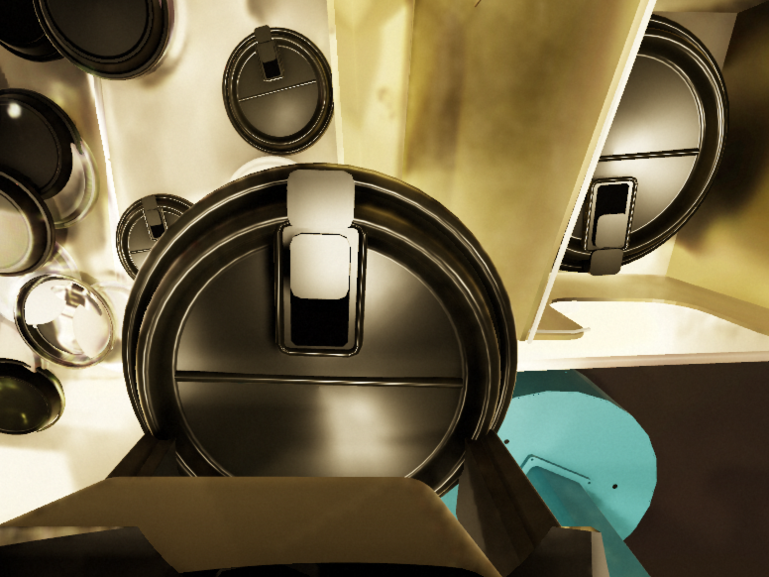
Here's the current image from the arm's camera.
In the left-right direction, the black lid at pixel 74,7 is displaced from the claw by 18.0 cm left.
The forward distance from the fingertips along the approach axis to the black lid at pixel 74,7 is 29.8 cm.
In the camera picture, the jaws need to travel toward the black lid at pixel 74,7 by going up.
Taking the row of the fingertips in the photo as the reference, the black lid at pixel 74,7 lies above it.
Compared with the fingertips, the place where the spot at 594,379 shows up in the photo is higher.
